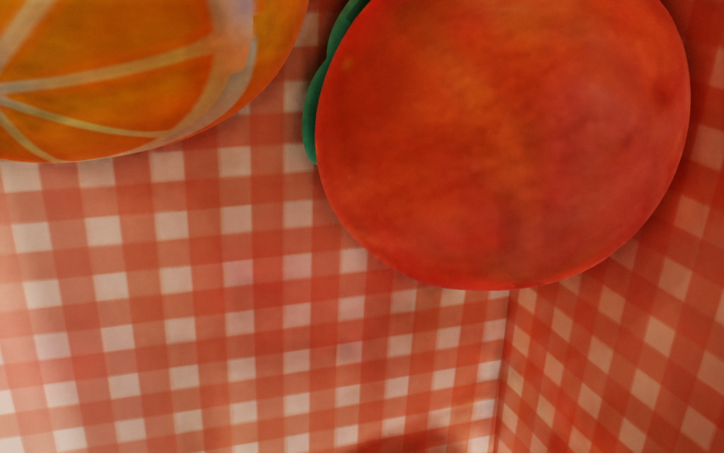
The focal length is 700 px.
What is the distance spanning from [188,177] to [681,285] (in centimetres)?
7.8

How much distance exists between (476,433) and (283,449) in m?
0.044

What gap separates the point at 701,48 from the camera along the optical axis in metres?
0.094

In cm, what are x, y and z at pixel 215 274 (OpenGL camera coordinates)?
(-2.5, -0.8, -12.3)

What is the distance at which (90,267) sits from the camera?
11.6 cm

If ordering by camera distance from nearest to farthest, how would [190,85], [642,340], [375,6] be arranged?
[190,85]
[375,6]
[642,340]

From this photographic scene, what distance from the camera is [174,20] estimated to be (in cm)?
6.1

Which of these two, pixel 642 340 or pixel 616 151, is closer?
pixel 616 151

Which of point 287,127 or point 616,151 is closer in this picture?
point 616,151

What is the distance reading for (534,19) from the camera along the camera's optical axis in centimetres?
7.8

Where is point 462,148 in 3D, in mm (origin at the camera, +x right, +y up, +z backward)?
(11, 9, -79)

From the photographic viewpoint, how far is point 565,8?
78mm

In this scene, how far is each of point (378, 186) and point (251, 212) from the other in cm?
3.7

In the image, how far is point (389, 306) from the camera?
5.38 inches

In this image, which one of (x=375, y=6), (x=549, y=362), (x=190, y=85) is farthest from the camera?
(x=549, y=362)

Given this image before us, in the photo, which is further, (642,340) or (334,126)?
(642,340)

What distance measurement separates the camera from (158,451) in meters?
0.136

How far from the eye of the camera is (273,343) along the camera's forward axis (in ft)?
0.436

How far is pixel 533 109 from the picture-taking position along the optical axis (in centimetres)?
7.6

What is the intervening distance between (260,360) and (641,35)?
0.088 m

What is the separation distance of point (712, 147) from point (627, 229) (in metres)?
0.021

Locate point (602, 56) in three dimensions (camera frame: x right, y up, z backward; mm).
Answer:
(26, 18, -76)

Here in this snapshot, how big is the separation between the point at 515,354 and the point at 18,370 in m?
0.095
